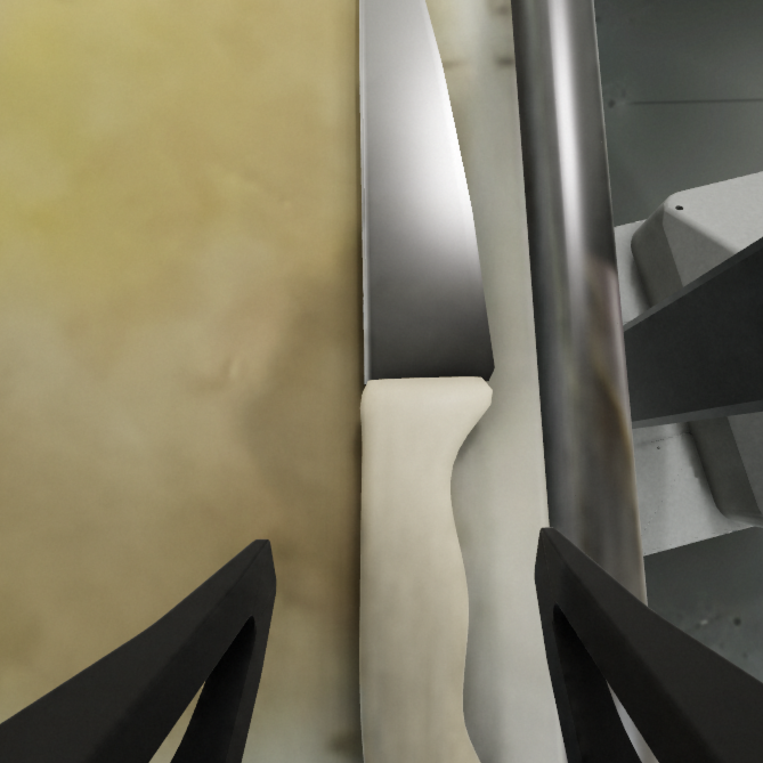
(1) What 3D move, in the hand's own frame, puts the fingertips on the knife near column 414, row 187? Give it in inches. Just the number. Use signs: + is right and down and forward.
Solution: +0.1, -2.5, +3.6
(2) How far does the arm still need to advance before the fingertips are even with the point at column 562, row 340? Give it in inches. Just the number.
Solution: 3.2
(3) Where is the point at column 17, row 152 vertically relative to where my hand is pointing, in the wrist camera image? Give it in inches. Just the number. Count down as positive.
Solution: -2.9
